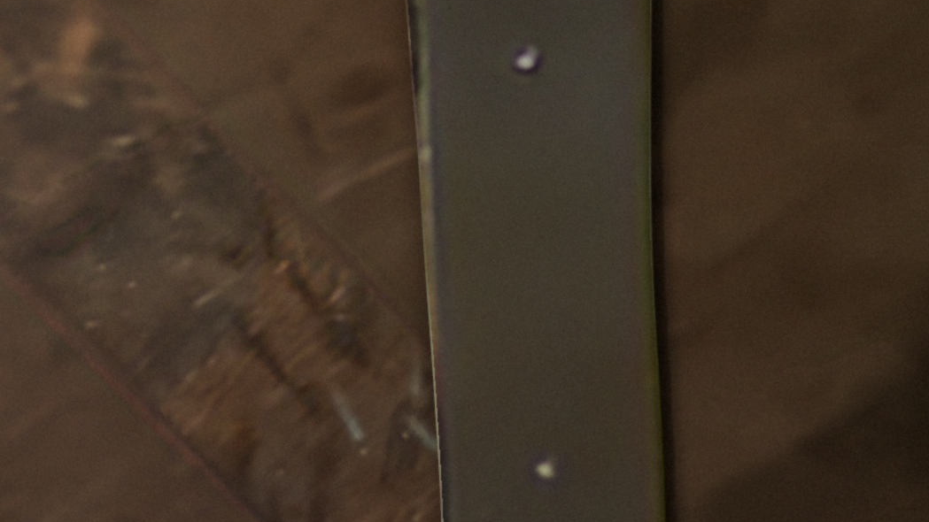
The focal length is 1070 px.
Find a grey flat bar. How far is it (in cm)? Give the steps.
Location: (503, 70)
Opposite edges: (419, 163), (651, 159)
Apparent size = √((651 − 419)² + (163 − 159)²) = 232 px
True size ≈ 4.9 cm
Depth = focal length × true size ÷ apparent size = 1070 × 4.9 ÷ 232 = 22.6 cm
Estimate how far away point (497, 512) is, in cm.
22.7
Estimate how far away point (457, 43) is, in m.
0.223
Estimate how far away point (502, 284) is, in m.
0.225
